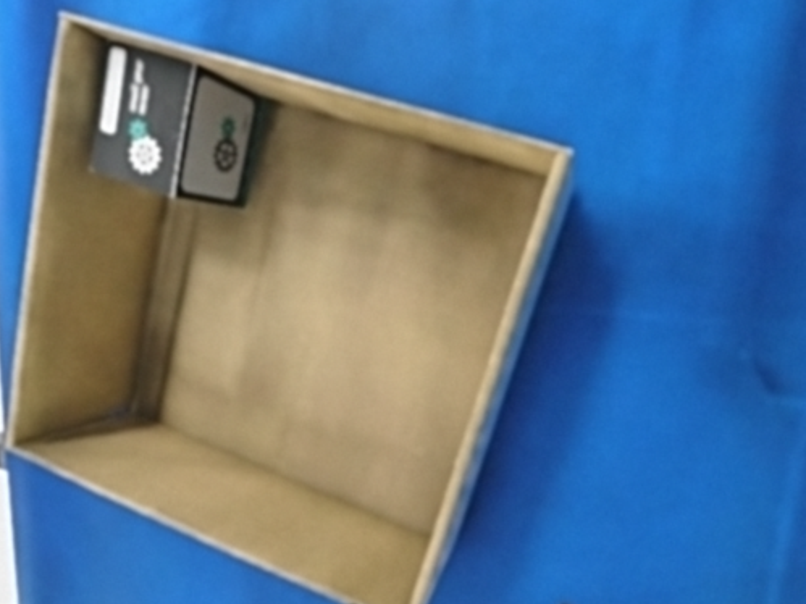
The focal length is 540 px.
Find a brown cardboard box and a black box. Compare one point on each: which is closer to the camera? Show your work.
Brown cardboard box: pixel (344, 428), depth ≈ 30.3 cm
Black box: pixel (173, 113), depth ≈ 23.9 cm
Depths: 23.9 < 30.3
Answer: black box
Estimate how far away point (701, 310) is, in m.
0.25
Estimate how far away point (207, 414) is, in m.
0.32
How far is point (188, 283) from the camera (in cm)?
31.3
